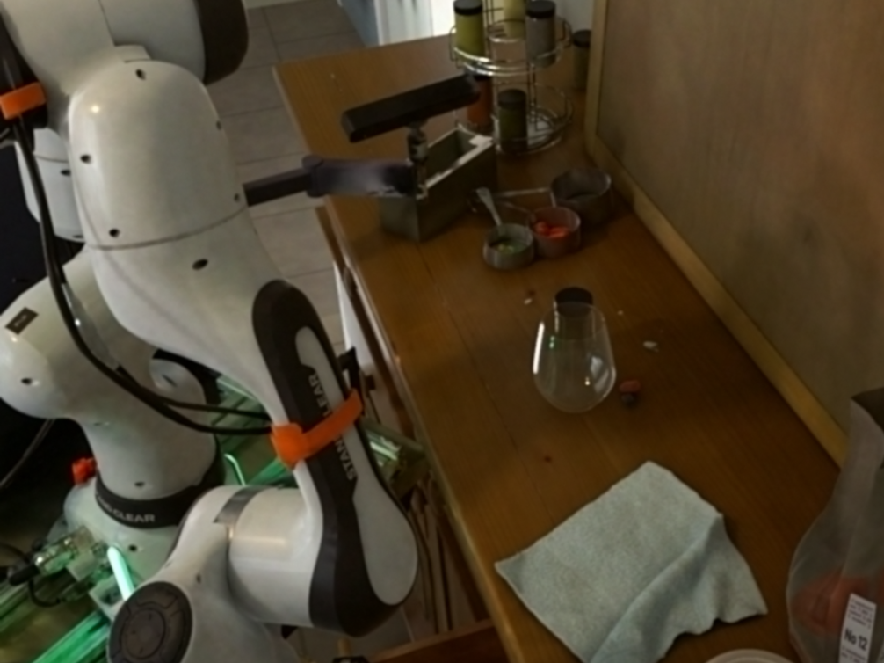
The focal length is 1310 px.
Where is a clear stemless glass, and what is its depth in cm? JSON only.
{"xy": [577, 327], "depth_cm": 146.7}
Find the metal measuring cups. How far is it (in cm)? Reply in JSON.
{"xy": [581, 199], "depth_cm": 181.0}
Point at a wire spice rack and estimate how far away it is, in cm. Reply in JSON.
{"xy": [538, 132], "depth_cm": 196.9}
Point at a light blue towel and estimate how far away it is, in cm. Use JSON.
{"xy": [684, 568], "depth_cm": 123.5}
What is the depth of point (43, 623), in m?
1.349
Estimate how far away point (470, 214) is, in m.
1.794
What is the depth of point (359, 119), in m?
1.536
